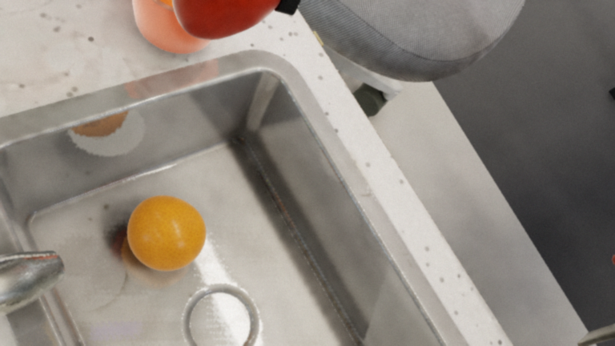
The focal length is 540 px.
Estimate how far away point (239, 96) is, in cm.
32.6
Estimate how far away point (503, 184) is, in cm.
112.9
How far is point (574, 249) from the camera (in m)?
1.125
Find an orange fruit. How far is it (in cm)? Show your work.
Location: (176, 237)
Endpoints: (127, 233), (205, 233)
Span in the image = 205 - 127 = 78 px
Actual span ≈ 4.1 cm
Depth = focal length · actual span / span in the image = 540 · 4.1 / 78 = 28.4 cm
